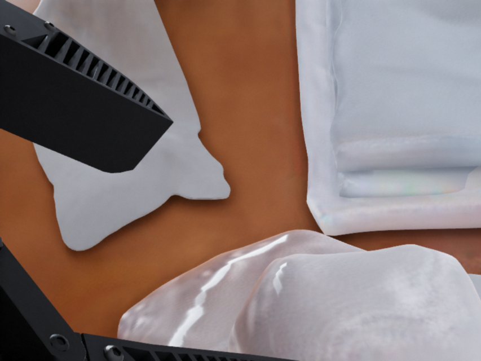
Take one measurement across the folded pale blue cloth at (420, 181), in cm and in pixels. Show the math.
Actual size ≈ 7.3 cm
Opposite edges: (337, 182), (466, 181)
Size in pixels = √((466 − 337)² + (182 − 181)²) = 129 px
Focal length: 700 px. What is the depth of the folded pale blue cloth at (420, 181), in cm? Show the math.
Distance from the camera = focal length × actual size ÷ size in pixels = 700 × 7.3 ÷ 129 = 39.6 cm
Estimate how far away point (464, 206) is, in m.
0.39
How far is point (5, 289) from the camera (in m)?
0.11
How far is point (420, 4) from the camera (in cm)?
50.9
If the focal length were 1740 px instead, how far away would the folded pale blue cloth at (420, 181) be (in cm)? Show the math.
Distance from the camera = focal length × actual size ÷ size in pixels = 1740 × 7.3 ÷ 129 = 98.5 cm
